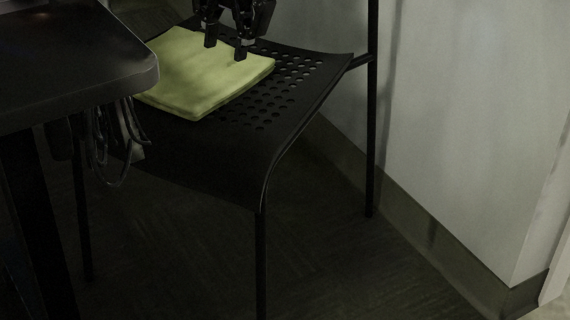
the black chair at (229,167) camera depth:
37.3 inches
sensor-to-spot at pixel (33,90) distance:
19.9 inches
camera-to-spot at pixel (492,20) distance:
40.5 inches
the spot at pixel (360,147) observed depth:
58.7 inches
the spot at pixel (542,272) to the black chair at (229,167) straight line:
25.5 inches
